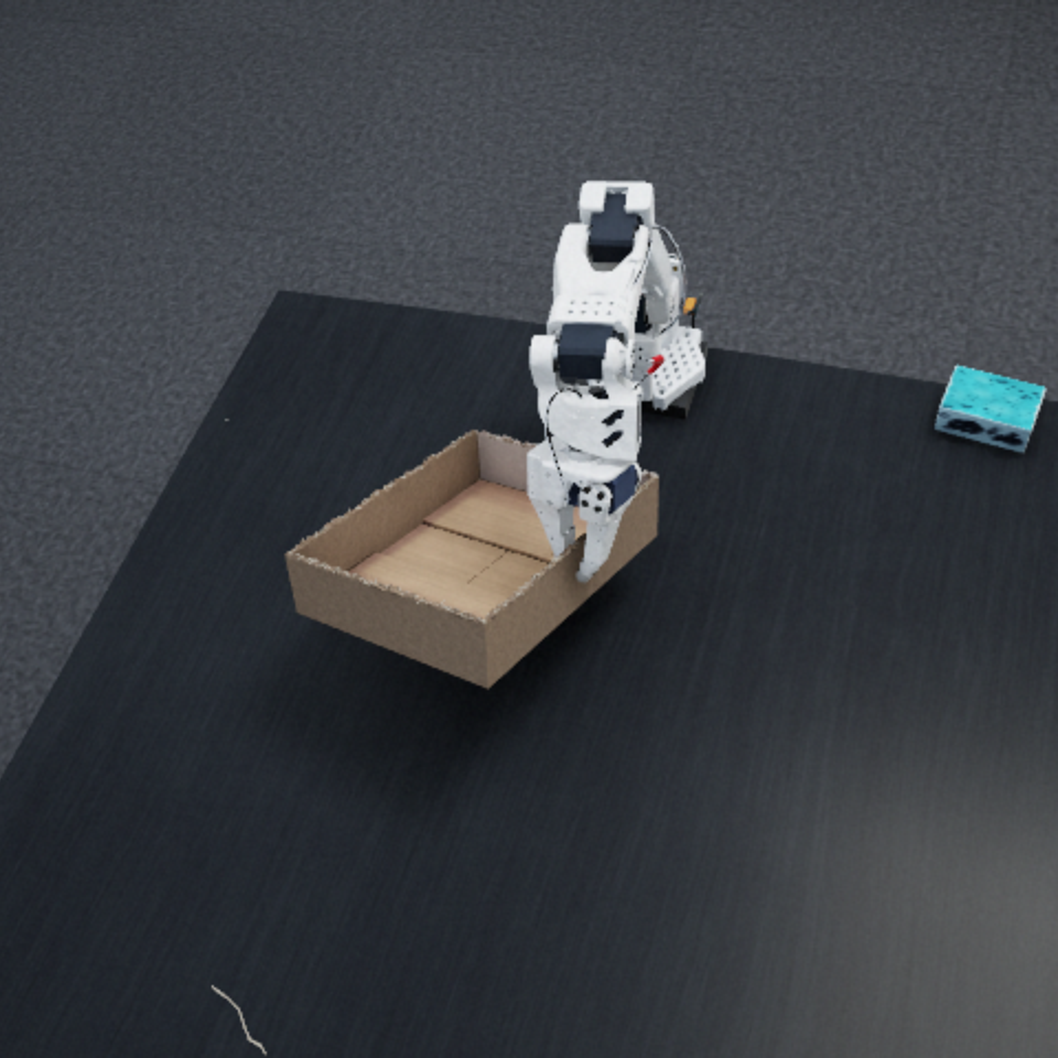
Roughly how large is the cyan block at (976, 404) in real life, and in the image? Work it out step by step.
Real span ≈ 7.2 cm
Edges: (943, 395), (1035, 420)
Span in the image = √((1035 - 943)² + (420 - 395)²) = 95 px
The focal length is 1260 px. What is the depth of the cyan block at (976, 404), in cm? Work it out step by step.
Distance = focal length · real span / span in the image = 1260 · 7.2 / 95 = 95.5 cm
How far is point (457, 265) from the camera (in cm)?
189.3
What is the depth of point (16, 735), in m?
1.522
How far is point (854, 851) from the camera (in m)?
0.850
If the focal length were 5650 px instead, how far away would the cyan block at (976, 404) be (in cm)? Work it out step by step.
Distance = focal length · real span / span in the image = 5650 · 7.2 / 95 = 428.2 cm
